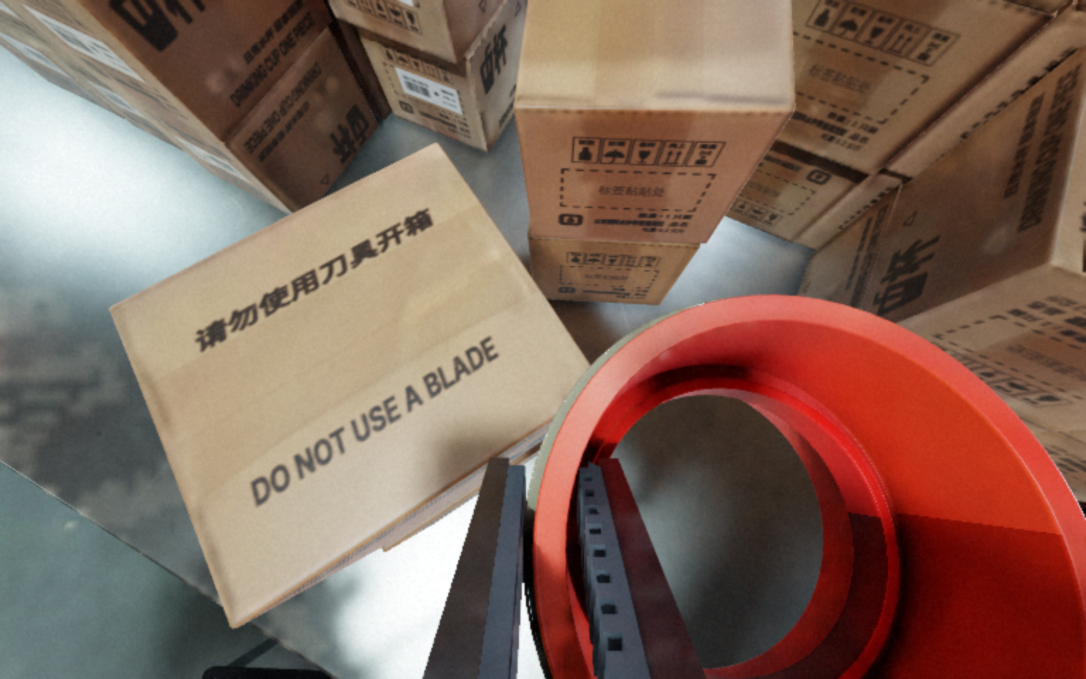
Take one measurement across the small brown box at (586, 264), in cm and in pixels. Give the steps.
Actual span: about 12.9 cm
Edges: (530, 256), (677, 279)
Span in the image = sqrt((677 - 530)^2 + (279 - 256)^2) = 149 px
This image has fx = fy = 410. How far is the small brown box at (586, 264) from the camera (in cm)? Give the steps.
Depth = focal length * actual span / span in the image = 410 * 12.9 / 149 = 35.5 cm
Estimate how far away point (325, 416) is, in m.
0.147
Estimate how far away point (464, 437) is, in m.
0.145
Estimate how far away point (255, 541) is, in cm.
13.6
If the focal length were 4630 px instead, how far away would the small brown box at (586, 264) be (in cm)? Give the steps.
Depth = focal length * actual span / span in the image = 4630 * 12.9 / 149 = 400.9 cm
